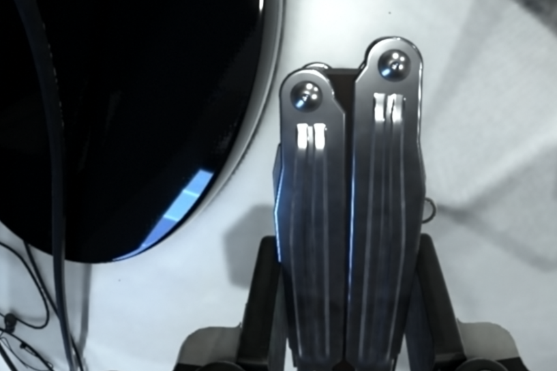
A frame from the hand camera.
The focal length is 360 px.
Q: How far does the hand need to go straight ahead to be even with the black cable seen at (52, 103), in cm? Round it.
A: roughly 2 centimeters
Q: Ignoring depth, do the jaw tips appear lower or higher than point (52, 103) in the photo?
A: lower
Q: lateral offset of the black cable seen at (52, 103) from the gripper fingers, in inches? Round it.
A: 4 inches left
